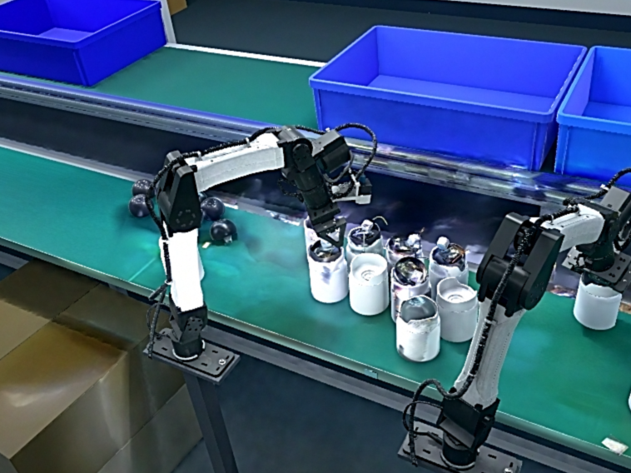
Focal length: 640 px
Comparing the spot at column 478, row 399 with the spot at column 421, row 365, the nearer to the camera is the spot at column 478, row 399.
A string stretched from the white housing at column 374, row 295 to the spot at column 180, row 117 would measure 83 cm.
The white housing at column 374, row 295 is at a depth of 145 cm.
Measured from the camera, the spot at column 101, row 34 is 204 cm away.
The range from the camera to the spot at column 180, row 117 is 188 cm.
